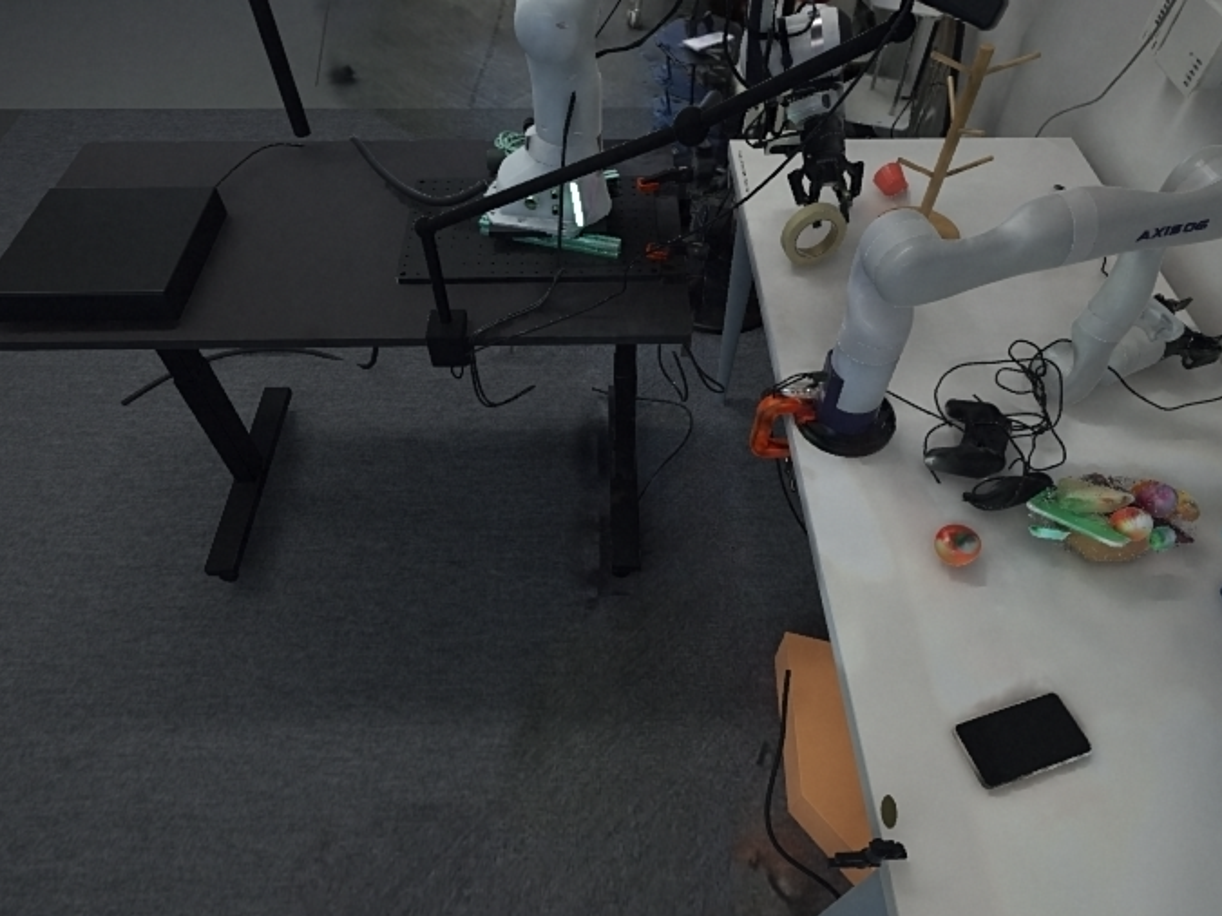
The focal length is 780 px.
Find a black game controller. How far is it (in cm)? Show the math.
Location: (971, 462)
Opposite edges: (934, 448), (1004, 453)
Size in the image = sqrt((1004 - 934)**2 + (453 - 448)**2) = 70 px
Physical size ~ 9.9 cm
Distance = focal length * physical size / size in the image = 780 * 9.9 / 70 = 110.3 cm
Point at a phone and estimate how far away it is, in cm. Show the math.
Location: (1020, 750)
Opposite edges: (1010, 705), (1033, 774)
Size in the image = sqrt((1033 - 1010)**2 + (774 - 705)**2) = 73 px
Physical size ~ 8.4 cm
Distance = focal length * physical size / size in the image = 780 * 8.4 / 73 = 89.8 cm
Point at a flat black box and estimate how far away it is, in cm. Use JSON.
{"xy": [131, 259], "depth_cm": 128.1}
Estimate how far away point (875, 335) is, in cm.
105.4
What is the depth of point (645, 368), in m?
2.33
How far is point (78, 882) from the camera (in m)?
1.52
